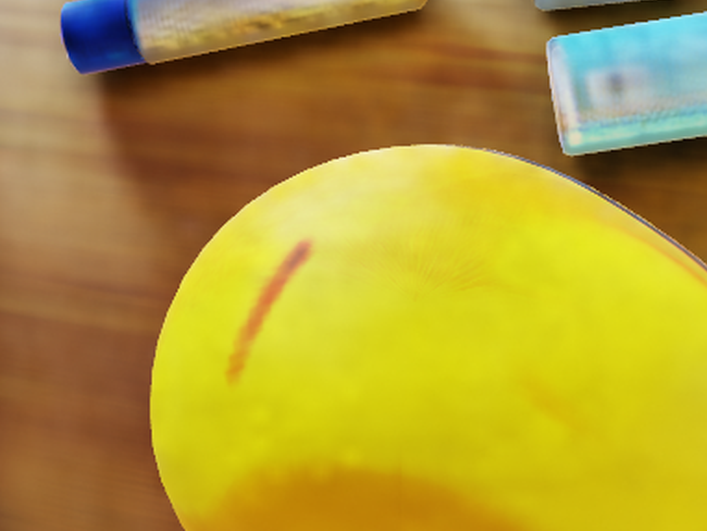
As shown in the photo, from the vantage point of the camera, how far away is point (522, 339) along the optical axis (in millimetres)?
216

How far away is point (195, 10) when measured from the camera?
0.401 m

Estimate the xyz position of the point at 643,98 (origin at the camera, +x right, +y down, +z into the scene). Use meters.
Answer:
(0.087, -0.050, 0.352)

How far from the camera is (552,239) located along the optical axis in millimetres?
225

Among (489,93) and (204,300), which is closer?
(204,300)

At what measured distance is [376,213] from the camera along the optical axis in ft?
0.762

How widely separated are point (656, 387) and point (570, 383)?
16mm

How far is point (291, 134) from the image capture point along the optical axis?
0.405m

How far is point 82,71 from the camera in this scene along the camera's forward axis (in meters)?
0.418

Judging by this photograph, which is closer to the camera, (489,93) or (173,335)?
(173,335)

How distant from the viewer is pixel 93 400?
15.06 inches

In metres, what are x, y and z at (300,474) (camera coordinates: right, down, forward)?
(-0.010, 0.039, 0.223)

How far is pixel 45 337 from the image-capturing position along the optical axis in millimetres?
395

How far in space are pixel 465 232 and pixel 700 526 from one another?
7.0cm

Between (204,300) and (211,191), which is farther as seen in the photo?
(211,191)

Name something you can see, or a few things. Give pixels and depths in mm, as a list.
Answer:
- blue spray bottle [704, 78]: 349 mm

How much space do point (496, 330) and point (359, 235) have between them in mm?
33
